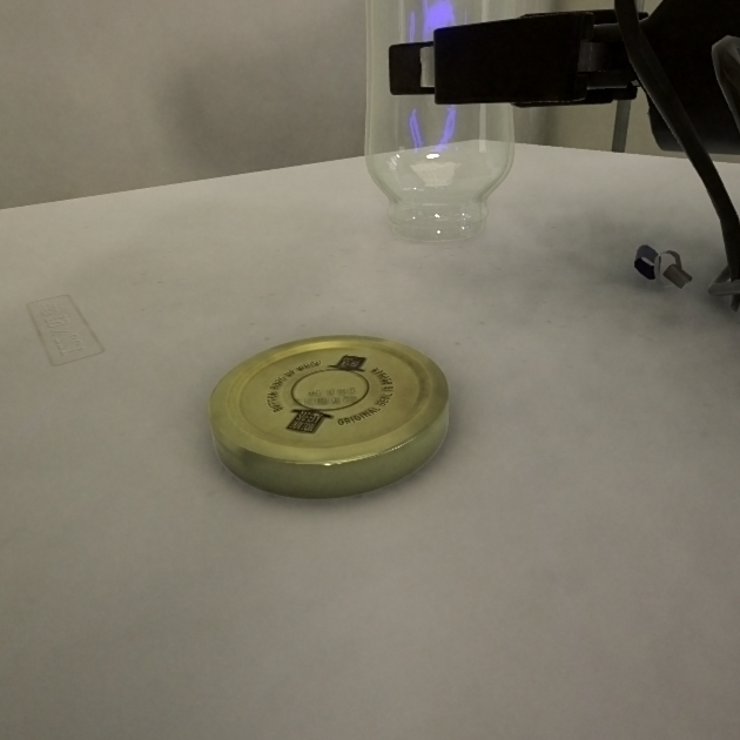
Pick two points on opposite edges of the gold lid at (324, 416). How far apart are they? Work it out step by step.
Actual size: about 6.1 cm
Edges: (207, 416), (448, 416)
Size in the image = 448 - 207 = 241 px
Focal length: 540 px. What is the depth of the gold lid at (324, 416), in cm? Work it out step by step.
Distance from the camera = focal length * actual size / size in the image = 540 * 6.1 / 241 = 13.7 cm
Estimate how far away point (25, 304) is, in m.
0.246
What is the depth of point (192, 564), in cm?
11.1
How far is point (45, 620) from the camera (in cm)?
10.1
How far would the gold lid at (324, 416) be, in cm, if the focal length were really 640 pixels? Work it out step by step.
Distance from the camera = focal length * actual size / size in the image = 640 * 6.1 / 241 = 16.2 cm
